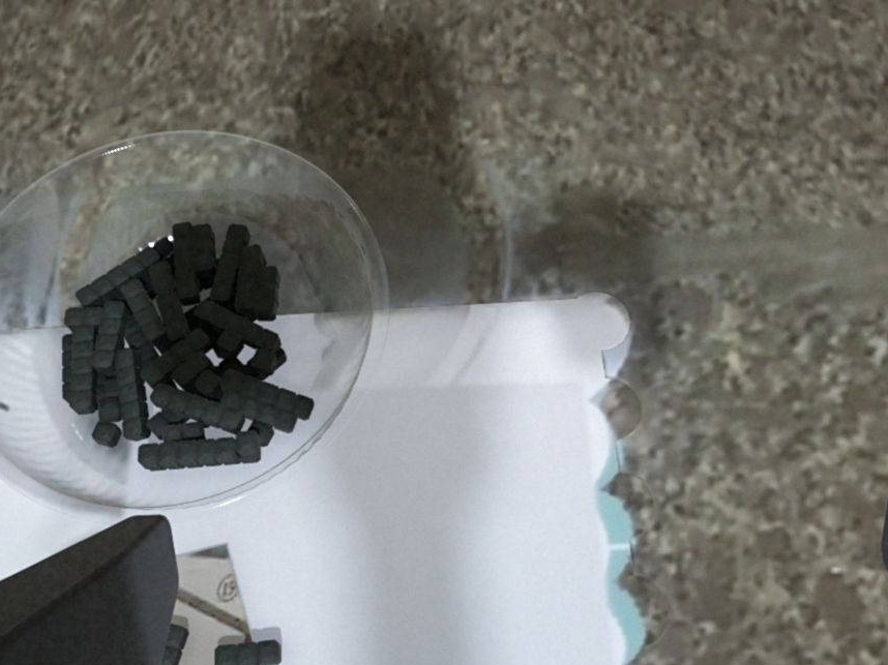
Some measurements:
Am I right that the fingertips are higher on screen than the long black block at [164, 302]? no
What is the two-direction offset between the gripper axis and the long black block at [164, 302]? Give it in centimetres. left 12.4; down 3.6
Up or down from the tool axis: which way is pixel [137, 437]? down
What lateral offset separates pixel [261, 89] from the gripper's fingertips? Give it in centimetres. left 9.5
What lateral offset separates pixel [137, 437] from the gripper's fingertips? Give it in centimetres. left 13.1
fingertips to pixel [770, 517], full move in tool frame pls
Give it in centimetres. right 12.2; down 11.4; forward 21.6
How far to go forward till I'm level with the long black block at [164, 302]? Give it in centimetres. 26.9
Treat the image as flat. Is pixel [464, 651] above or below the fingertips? below
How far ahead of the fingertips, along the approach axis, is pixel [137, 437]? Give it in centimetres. 23.7
